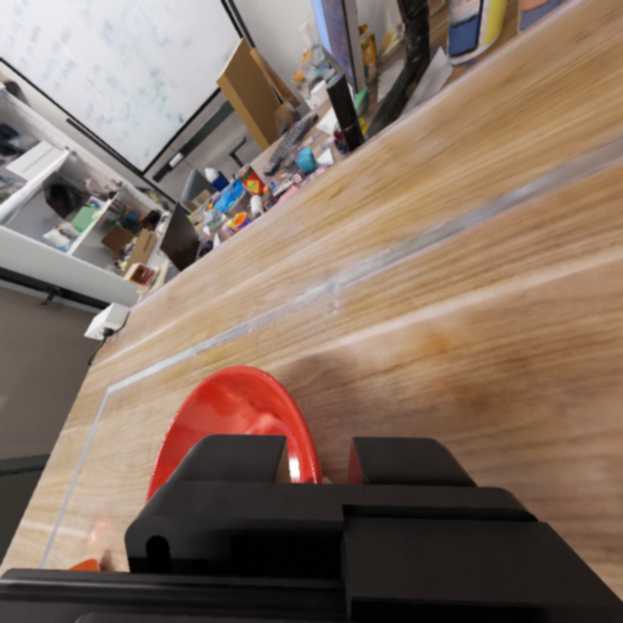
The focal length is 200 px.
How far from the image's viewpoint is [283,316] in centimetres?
28.3

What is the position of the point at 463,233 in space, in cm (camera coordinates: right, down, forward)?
(15.7, -8.1, 20.1)

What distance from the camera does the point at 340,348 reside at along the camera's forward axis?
22.0 cm

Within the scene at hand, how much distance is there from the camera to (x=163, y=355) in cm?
41.6

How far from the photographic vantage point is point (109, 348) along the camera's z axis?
59.9 centimetres

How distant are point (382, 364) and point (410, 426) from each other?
0.177 ft

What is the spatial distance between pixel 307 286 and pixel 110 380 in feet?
1.951

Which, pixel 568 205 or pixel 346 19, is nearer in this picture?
pixel 568 205

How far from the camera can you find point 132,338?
1.768 feet

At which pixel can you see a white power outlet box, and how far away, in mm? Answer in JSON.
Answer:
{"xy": [101, 323], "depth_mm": 581}

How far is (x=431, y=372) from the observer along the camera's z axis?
0.169m

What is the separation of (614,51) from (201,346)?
0.621m

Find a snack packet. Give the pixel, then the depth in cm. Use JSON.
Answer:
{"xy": [297, 177], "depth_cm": 64.0}

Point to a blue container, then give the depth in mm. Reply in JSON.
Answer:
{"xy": [220, 201], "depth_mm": 740}

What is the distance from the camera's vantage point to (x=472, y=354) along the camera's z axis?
160 millimetres

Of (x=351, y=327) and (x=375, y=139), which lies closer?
(x=351, y=327)

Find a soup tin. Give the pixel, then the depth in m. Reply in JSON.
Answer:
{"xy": [247, 171], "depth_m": 0.690}

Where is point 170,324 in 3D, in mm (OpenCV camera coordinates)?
(-327, 31, 455)

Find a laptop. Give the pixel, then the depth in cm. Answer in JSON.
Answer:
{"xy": [183, 240], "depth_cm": 75.8}

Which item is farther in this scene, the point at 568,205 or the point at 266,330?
the point at 266,330

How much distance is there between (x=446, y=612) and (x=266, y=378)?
0.425 ft

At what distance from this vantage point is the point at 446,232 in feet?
0.693
